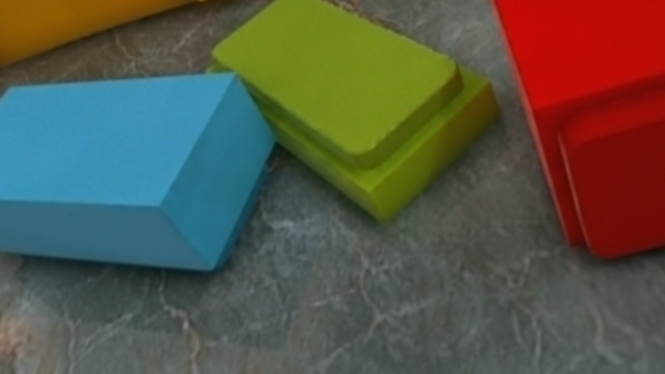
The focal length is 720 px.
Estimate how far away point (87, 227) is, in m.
0.131
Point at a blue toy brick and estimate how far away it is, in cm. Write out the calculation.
Position in the image: (29, 176)
Edge pixels: (89, 260), (105, 81)
Apparent size = sqrt((105 - 89)^2 + (260 - 81)^2) = 180 px
Physical size: about 3.7 cm
Depth = focal length * physical size / apparent size = 720 * 3.7 / 180 = 14.8 cm
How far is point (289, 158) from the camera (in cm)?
15.0
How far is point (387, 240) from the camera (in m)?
0.126
